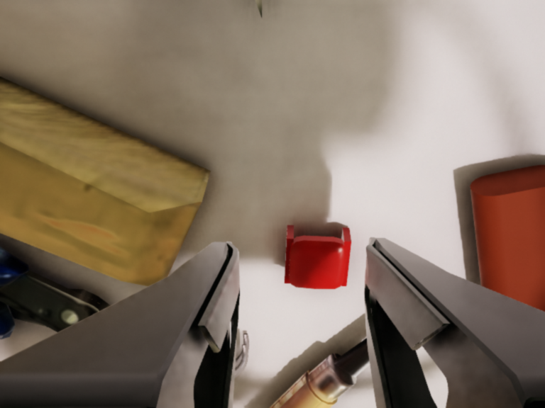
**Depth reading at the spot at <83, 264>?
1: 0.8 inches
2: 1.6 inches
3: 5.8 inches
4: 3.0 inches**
3: 5.8 inches

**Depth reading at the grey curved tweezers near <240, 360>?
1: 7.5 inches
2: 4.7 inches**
1: 7.5 inches

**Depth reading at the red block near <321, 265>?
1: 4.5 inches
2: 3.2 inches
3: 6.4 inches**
3: 6.4 inches

